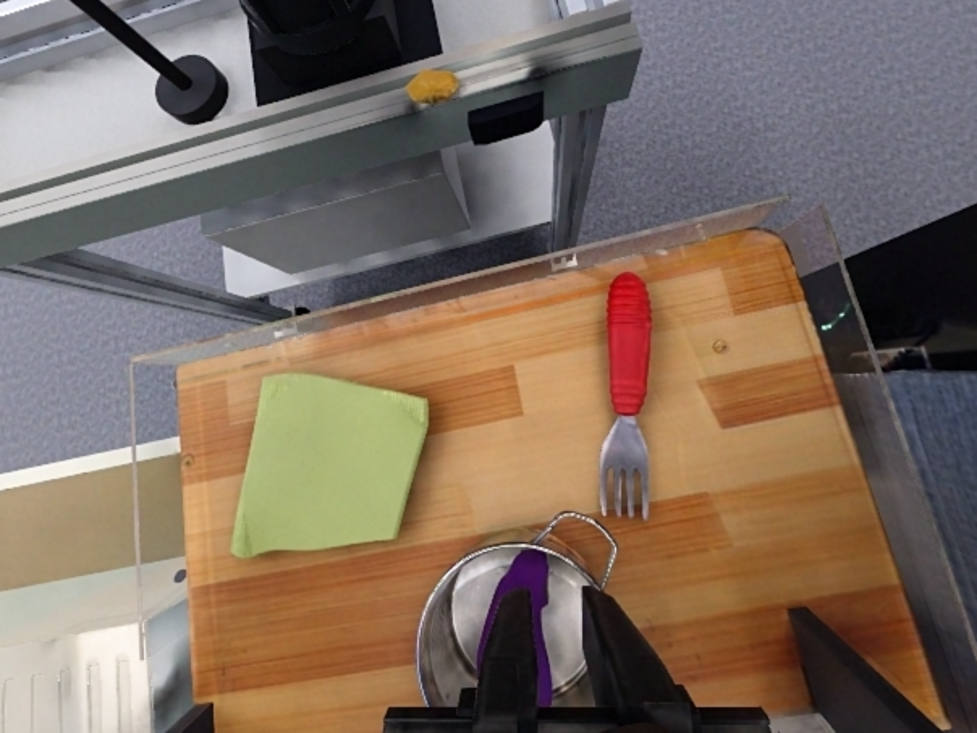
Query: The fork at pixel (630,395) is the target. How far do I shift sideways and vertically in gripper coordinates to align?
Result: 44 mm right and 82 mm up
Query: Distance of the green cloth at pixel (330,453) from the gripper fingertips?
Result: about 139 mm
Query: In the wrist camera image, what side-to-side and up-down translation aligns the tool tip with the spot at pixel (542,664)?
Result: 3 mm left and 41 mm down
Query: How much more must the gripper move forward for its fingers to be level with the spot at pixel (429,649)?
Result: about 29 mm
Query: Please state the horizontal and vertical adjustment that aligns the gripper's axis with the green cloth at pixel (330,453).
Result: 120 mm left and 48 mm up
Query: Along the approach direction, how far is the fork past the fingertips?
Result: about 35 mm
